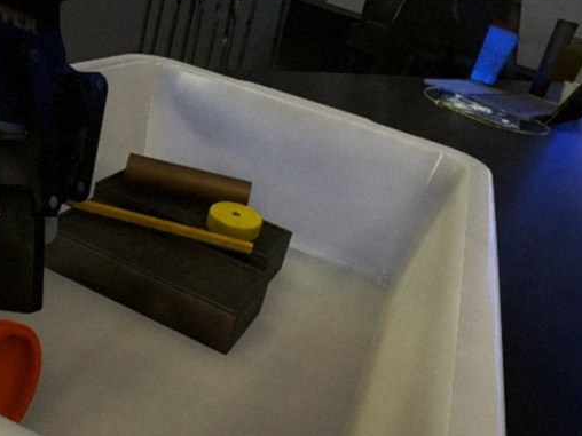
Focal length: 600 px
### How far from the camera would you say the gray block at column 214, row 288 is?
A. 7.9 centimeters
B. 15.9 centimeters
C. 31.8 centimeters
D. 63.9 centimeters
C

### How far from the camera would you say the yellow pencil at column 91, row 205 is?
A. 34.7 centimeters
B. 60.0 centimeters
A

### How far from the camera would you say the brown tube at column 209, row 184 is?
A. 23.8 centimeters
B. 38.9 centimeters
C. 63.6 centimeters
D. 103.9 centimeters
B

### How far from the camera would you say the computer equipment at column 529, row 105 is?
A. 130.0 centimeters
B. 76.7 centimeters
A

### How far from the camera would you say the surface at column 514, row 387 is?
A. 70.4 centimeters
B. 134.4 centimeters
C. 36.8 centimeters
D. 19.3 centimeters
C

